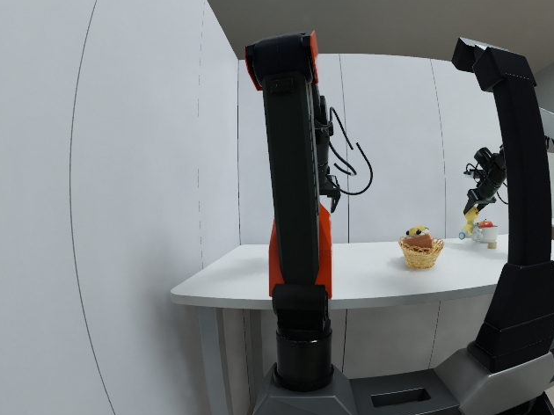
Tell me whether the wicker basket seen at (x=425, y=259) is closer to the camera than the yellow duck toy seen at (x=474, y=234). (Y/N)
Y
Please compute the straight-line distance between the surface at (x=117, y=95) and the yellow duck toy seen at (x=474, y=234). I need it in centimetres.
98.7
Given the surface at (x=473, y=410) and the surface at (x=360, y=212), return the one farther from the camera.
surface at (x=360, y=212)
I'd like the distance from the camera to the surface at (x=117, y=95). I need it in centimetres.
32.7
